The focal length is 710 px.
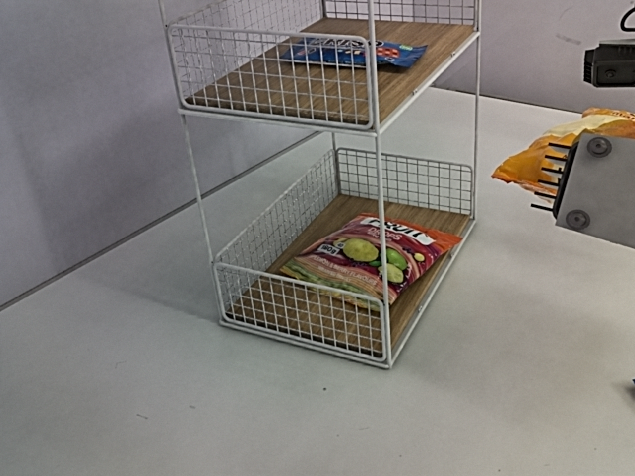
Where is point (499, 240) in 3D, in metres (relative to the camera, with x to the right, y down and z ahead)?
(0.222, 0.003, 0.869)

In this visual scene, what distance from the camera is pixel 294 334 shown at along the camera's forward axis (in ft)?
2.389

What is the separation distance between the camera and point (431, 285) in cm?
78.8

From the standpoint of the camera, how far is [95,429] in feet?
2.110

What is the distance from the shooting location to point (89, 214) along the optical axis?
906 millimetres

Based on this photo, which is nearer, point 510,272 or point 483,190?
point 510,272

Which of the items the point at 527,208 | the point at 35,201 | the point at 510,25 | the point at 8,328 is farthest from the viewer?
the point at 510,25

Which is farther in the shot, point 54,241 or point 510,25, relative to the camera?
point 510,25

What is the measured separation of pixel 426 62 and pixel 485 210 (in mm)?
306

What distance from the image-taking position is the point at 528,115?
1.196 meters

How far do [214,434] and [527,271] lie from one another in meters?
0.398

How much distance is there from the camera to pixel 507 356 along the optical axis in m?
0.688

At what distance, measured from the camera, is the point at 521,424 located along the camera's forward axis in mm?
613

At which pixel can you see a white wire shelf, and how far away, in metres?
(211,113), 0.626 metres

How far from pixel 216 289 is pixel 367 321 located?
0.160 metres

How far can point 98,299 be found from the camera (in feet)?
2.689

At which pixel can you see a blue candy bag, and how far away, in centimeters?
(395, 53), 68.1 centimeters

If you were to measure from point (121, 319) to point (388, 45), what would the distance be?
408 mm

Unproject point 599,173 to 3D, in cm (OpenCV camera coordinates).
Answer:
(9.7, -2.2, 24.5)
